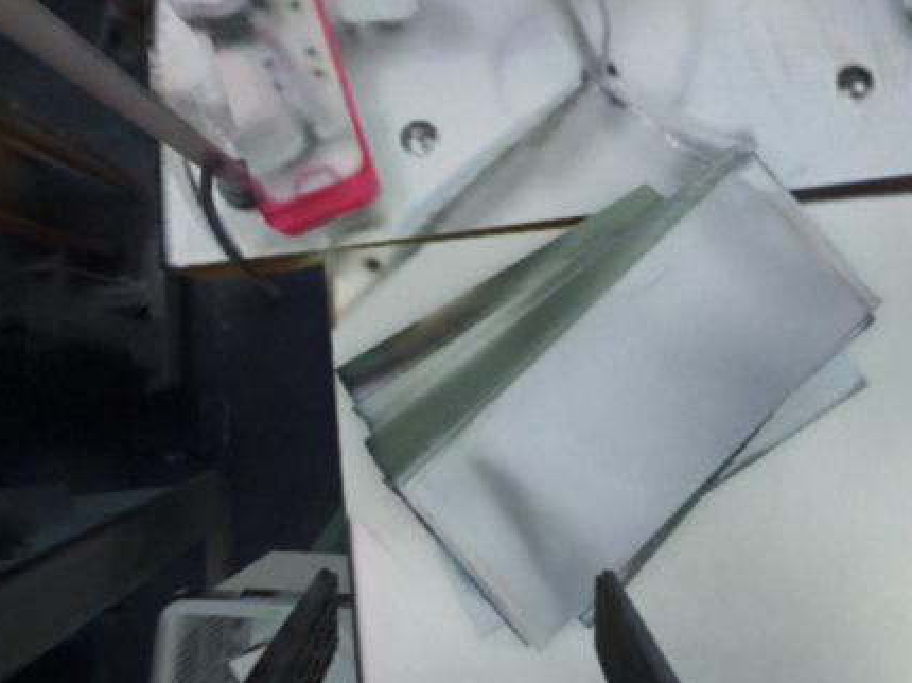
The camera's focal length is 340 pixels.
The lateral offset of the spot at pixel (x=503, y=374) from the gripper fingertips is 0.8 inches to the right.
The lateral offset of the spot at pixel (x=308, y=158) from the gripper fingertips is 3.7 inches to the left.
The lateral offset of the spot at pixel (x=611, y=552) from the gripper fingertips is 3.1 inches to the right.
For the arm to point straight at the spot at pixel (x=503, y=374), its up/down shift in the gripper's own frame is 2.4 inches up.
